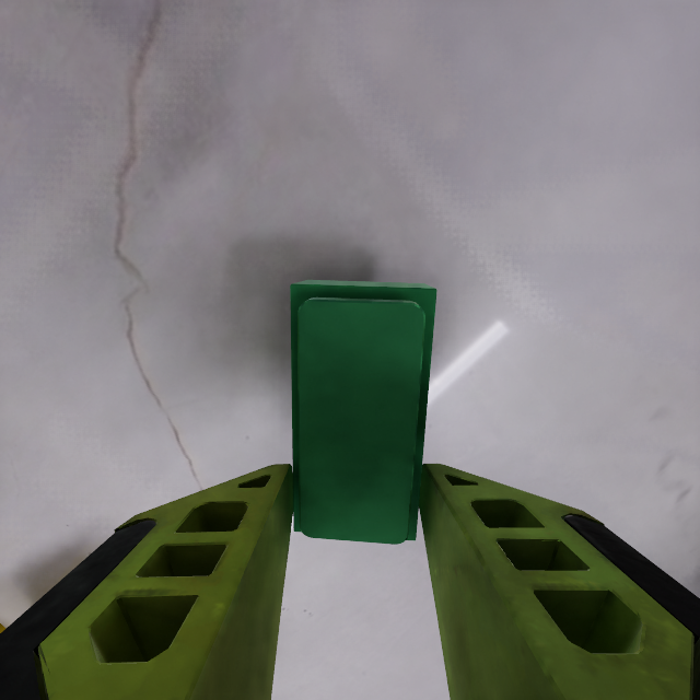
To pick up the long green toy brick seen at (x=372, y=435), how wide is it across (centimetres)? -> approximately 3.2 cm
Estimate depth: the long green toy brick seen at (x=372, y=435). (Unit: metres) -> approximately 0.080 m
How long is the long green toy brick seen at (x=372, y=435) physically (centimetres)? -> approximately 6.2 cm
